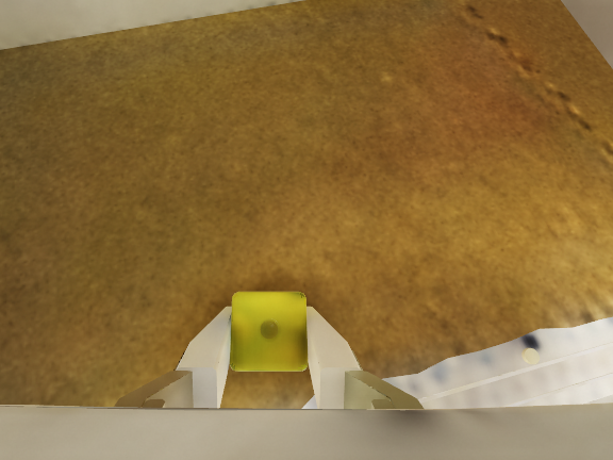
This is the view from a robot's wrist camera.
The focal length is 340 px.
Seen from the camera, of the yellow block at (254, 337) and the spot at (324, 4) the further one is the spot at (324, 4).
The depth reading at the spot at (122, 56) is 25.0 centimeters.
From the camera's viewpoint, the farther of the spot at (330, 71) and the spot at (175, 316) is the spot at (330, 71).
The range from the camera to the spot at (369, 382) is 10.9 centimeters.
